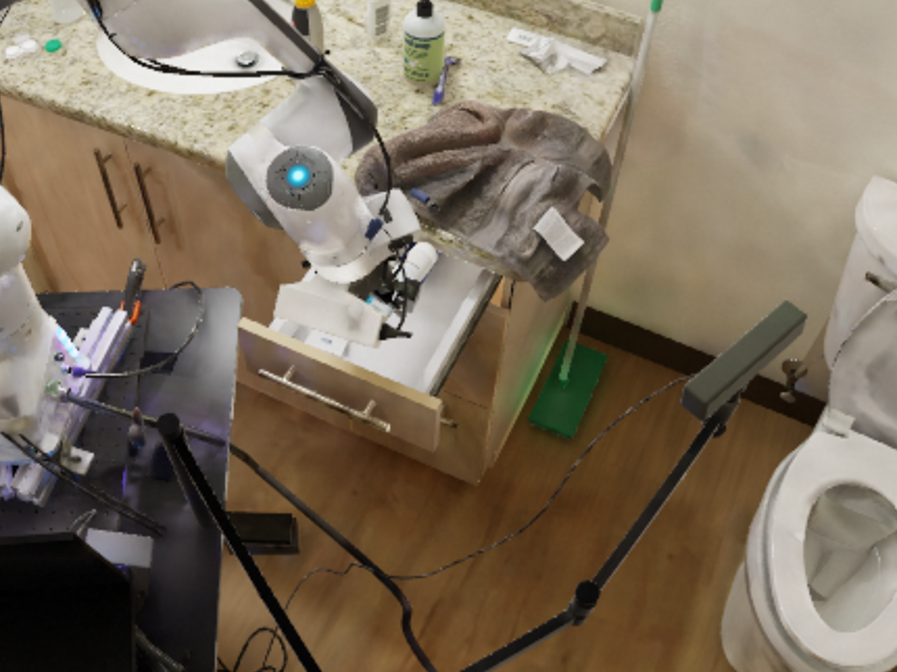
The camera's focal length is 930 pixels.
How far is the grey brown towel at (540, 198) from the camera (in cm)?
135.0
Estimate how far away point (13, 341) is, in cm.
109.7
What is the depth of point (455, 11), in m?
1.623
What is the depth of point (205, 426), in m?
1.253
